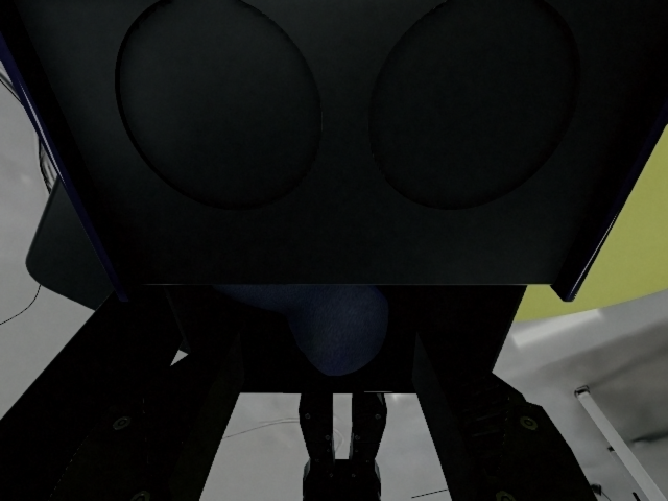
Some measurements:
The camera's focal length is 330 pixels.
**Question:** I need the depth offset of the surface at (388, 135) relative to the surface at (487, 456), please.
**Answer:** 53 mm.

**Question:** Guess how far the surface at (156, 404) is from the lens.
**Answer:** 104 mm.

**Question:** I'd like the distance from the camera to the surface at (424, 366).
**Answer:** 129 mm.

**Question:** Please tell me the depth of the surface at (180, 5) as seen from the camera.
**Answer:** 117 mm.

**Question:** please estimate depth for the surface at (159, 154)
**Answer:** 147 mm.

